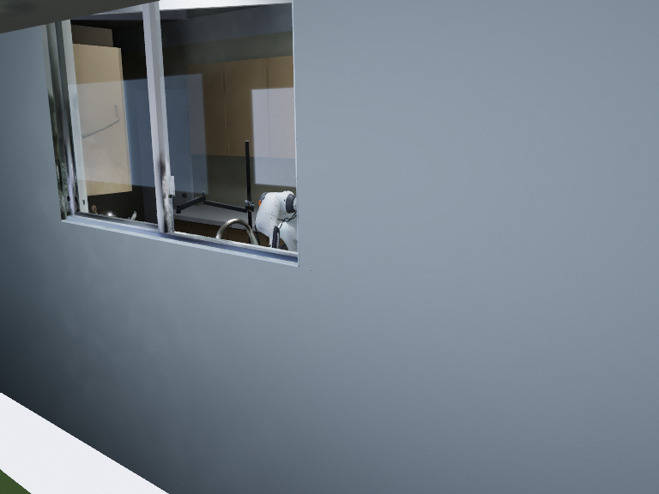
the spot at pixel [346, 390] distance from viewpoint (feet): 6.6
depth reading for the spot at pixel [428, 483] (feet): 6.2
the spot at pixel [526, 260] depth from viewpoint (feet): 5.1
depth of the spot at pixel [317, 250] (feet): 6.5
